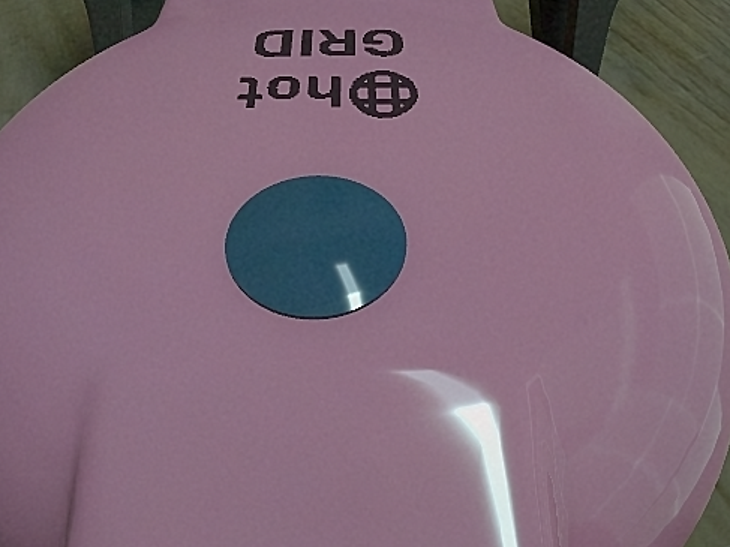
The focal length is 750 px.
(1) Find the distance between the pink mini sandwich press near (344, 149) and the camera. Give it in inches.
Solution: Close to 3.9 in.
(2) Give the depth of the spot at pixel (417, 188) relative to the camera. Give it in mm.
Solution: It's 95 mm away.
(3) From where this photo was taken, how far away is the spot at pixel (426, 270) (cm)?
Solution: 8.7 cm from the camera.
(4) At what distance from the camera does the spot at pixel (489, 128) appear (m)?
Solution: Around 0.103 m.
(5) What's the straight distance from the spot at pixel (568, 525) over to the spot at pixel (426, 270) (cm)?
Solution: Just about 3.0 cm.
